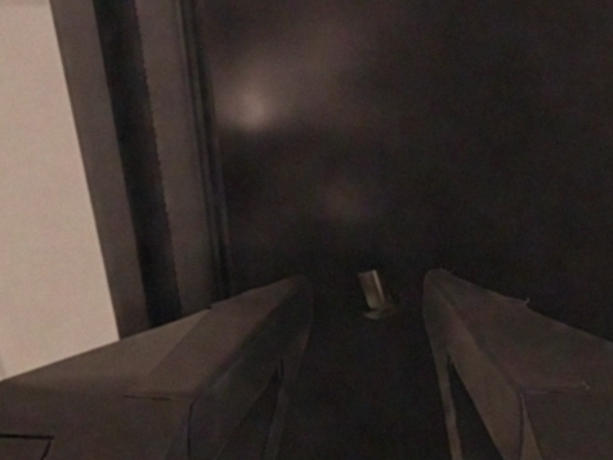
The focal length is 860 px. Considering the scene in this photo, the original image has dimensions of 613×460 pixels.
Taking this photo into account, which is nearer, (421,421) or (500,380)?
(500,380)

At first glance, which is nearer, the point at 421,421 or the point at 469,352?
the point at 469,352

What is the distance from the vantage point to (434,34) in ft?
0.504

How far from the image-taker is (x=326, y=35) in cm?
15.5

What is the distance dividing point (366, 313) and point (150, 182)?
51 millimetres

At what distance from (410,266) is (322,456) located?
57mm

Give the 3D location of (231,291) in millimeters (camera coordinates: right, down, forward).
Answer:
(-15, 13, 176)

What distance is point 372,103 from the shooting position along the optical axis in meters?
0.160

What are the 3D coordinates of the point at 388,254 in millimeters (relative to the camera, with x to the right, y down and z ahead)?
(17, 5, 176)

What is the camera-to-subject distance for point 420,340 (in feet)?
0.610

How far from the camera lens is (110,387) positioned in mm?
100

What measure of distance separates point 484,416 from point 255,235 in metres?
0.075

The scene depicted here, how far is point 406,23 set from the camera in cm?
15.3

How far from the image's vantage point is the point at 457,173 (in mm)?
166

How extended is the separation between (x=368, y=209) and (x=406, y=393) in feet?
0.158

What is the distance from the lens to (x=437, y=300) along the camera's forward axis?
154 millimetres
